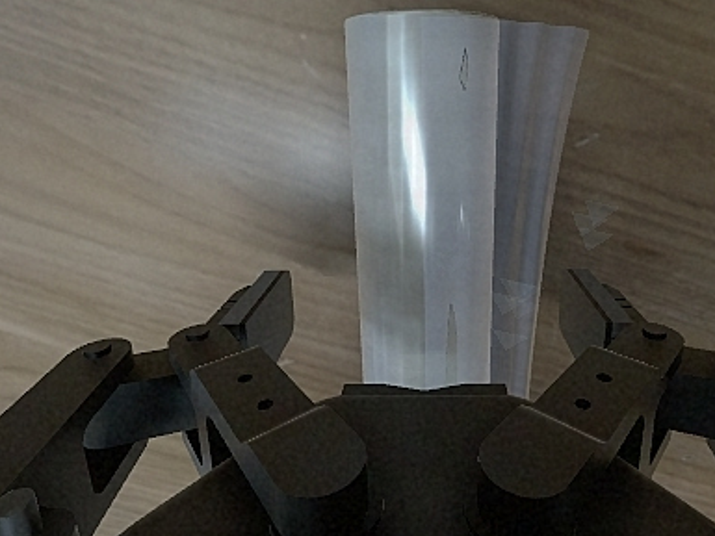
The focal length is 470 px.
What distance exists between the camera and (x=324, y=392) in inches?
8.22

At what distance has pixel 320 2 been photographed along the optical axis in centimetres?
14.9

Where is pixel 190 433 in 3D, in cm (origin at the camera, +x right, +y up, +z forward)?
(-3.4, -3.4, 11.6)

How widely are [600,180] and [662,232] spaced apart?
0.03 m

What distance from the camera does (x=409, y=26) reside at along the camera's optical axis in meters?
0.11

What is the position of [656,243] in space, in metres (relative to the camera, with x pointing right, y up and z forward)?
(0.113, 0.010, 0.163)

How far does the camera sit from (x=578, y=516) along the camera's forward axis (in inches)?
2.49

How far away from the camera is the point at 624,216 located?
0.16 meters

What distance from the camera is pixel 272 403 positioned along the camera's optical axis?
0.271ft

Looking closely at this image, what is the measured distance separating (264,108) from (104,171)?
64mm

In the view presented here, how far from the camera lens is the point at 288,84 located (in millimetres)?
162

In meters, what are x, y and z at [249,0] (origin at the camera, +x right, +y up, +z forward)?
(-0.035, 0.090, 0.153)

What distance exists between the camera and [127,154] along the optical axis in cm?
18.1

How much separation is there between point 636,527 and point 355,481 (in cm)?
3.6

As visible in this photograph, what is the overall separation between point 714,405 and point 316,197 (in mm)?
133

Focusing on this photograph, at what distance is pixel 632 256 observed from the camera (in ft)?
0.55

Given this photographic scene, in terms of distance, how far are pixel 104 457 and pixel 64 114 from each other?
0.13 metres

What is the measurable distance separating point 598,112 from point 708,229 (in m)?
0.06
